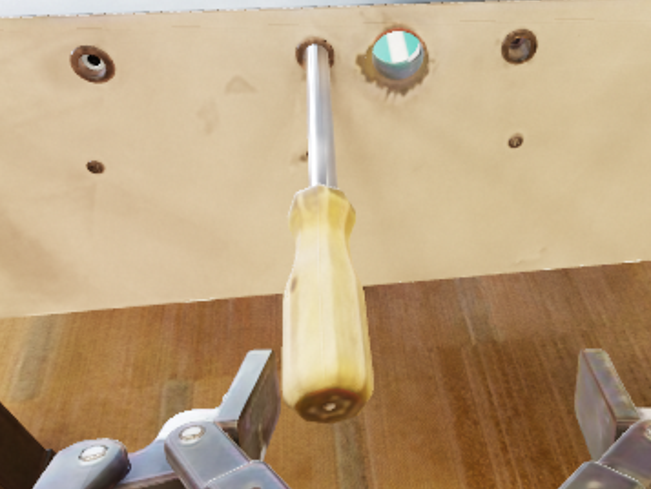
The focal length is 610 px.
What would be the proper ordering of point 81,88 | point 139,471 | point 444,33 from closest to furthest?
point 139,471, point 444,33, point 81,88

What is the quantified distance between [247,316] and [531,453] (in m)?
0.651

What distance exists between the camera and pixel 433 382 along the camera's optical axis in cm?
117.7

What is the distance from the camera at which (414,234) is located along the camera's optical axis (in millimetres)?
579

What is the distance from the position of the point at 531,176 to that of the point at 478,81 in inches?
4.50

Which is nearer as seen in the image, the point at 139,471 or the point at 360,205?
the point at 139,471

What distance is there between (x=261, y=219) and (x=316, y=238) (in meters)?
0.266

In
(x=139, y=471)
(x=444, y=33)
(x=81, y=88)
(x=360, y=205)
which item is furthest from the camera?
(x=360, y=205)

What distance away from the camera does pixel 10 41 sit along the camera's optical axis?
44.5 cm

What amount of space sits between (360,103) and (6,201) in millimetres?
296

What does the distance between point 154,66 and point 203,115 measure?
47mm

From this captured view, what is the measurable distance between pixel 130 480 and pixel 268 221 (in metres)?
0.437

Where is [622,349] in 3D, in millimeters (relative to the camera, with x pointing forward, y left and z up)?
(1177, -622, -219)

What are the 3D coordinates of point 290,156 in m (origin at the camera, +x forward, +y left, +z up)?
(0.512, 0.024, 0.071)

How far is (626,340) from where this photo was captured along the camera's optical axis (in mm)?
1191

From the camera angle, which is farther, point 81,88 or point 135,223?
point 135,223

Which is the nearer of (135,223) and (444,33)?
(444,33)

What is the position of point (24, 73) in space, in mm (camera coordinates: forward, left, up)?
(462, 197, 114)

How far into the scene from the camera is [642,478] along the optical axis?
0.105m

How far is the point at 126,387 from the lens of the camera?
1250mm

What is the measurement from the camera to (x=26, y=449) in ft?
3.401

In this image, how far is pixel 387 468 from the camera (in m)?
1.066

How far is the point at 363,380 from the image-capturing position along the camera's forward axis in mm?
247
